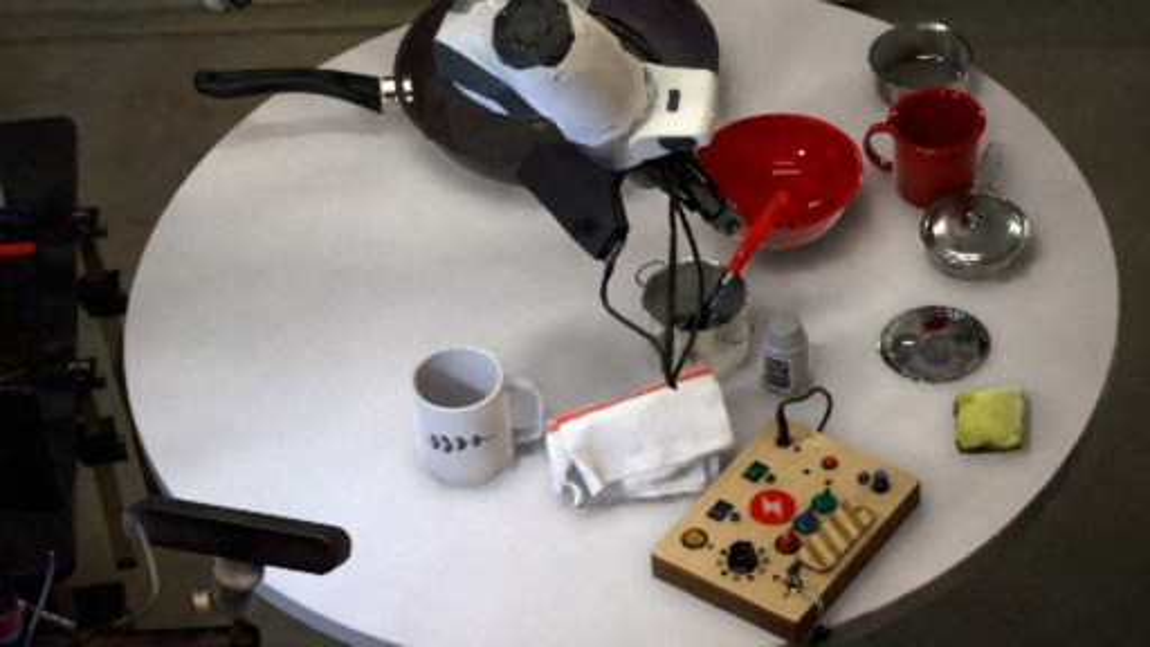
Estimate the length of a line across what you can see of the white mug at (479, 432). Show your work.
Real size ≈ 11.9 cm
Opposite edges: (479, 348), (479, 484)
Size in the image = 484 − 348 = 136 px
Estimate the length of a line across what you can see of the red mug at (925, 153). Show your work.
Real size ≈ 10.6 cm
Opposite edges: (893, 180), (982, 108)
Size in the image = √((982 − 893)² + (180 − 108)²) = 114 px
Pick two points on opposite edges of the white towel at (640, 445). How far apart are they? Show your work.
Real size ≈ 16.1 cm
Opposite edges: (550, 471), (729, 420)
Size in the image = √((729 − 550)² + (471 − 420)²) = 186 px
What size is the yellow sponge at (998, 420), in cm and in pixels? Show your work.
Real size ≈ 6.0 cm
Opposite edges: (955, 420), (1023, 420)
Size in the image = 1023 − 955 = 68 px
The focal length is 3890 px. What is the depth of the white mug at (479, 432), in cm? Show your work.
Distance = focal length × real size / size in the image = 3890 × 11.9 / 136 = 340.4 cm
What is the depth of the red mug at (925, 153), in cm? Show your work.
Distance = focal length × real size / size in the image = 3890 × 10.6 / 114 = 361.7 cm
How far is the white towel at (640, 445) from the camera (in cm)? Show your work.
Distance = focal length × real size / size in the image = 3890 × 16.1 / 186 = 336.7 cm
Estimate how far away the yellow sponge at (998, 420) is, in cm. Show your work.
Distance = focal length × real size / size in the image = 3890 × 6.0 / 68 = 343.2 cm
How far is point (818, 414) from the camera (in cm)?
343.2
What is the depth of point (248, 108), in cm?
493.3
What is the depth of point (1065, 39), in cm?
491.6
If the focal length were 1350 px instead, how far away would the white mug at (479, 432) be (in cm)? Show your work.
Distance = focal length × real size / size in the image = 1350 × 11.9 / 136 = 118.1 cm
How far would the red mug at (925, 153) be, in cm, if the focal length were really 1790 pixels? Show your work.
Distance = focal length × real size / size in the image = 1790 × 10.6 / 114 = 166.4 cm
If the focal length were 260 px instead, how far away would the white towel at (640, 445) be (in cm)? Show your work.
Distance = focal length × real size / size in the image = 260 × 16.1 / 186 = 22.5 cm
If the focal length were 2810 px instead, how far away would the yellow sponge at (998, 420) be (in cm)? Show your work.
Distance = focal length × real size / size in the image = 2810 × 6.0 / 68 = 247.9 cm
